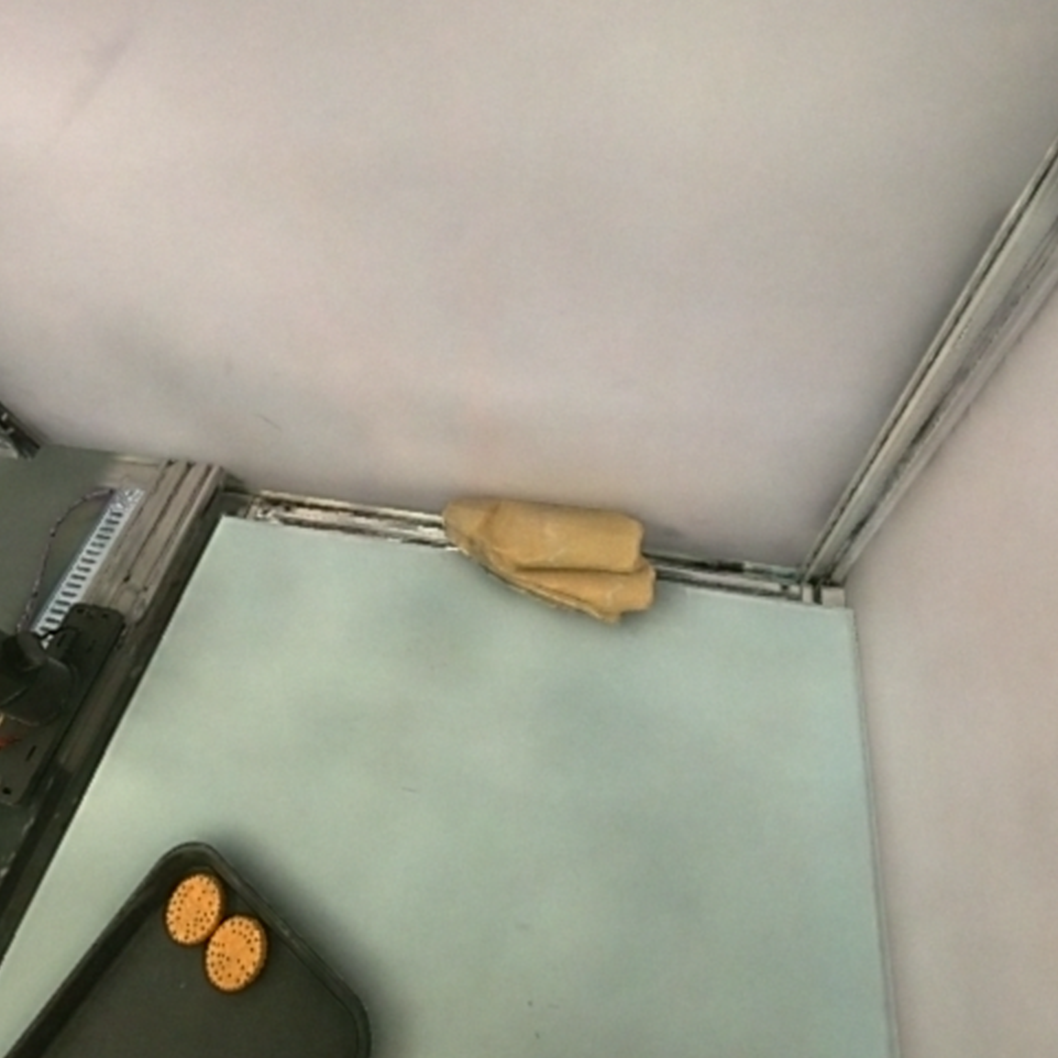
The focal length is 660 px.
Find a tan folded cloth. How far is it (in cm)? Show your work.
Location: (537, 539)
Opposite edges: (455, 547), (655, 571)
Size in pixels = √((655 − 455)² + (571 − 547)²) = 201 px
Actual size ≈ 21.2 cm
Distance = focal length × actual size / size in pixels = 660 × 21.2 / 201 = 69.6 cm
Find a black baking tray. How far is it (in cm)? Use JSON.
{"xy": [144, 1019], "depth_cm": 53.9}
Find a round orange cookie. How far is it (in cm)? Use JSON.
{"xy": [199, 909], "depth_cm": 56.9}
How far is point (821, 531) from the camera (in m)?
0.66
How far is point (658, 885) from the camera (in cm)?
54.2
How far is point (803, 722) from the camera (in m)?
0.60
